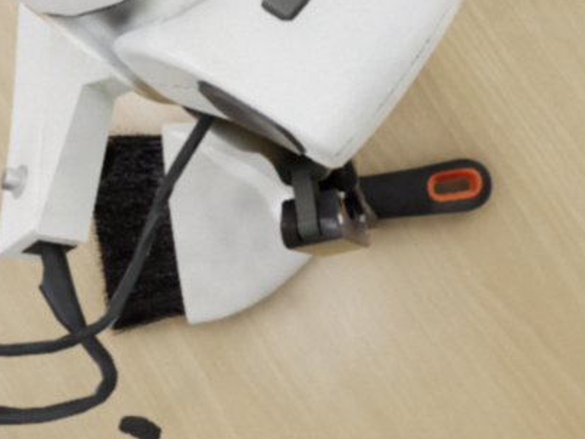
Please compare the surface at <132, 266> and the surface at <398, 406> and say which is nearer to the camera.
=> The surface at <132, 266>.
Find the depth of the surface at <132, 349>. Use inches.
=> 15.8 inches.
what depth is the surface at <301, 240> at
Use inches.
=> 9.1 inches.
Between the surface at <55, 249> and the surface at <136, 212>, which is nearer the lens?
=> The surface at <55, 249>.
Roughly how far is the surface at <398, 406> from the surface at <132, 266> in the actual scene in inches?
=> 10.1 inches.
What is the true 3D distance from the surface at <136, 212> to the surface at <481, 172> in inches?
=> 9.6 inches.
